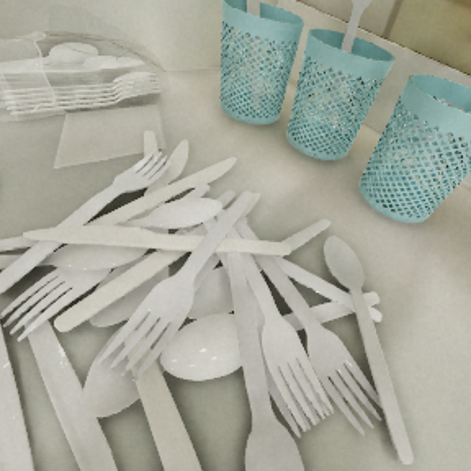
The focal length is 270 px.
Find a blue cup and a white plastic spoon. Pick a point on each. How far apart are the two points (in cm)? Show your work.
Blue cup: pixel (283, 31), depth ~ 27.8 cm
White plastic spoon: pixel (215, 358), depth ~ 14.3 cm
Difference in the image plane ~ 27.7 cm
Depth difference = 27.8 - 14.3 = 13.5 cm
Total distance = sqrt(difference in the image plane**2 + depth difference**2) = sqrt(27.7**2 + 13.5**2) = 30.8 cm
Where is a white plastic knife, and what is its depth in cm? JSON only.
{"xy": [167, 242], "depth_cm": 17.6}
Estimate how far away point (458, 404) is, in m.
0.165
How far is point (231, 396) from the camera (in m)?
0.142
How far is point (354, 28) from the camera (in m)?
0.276
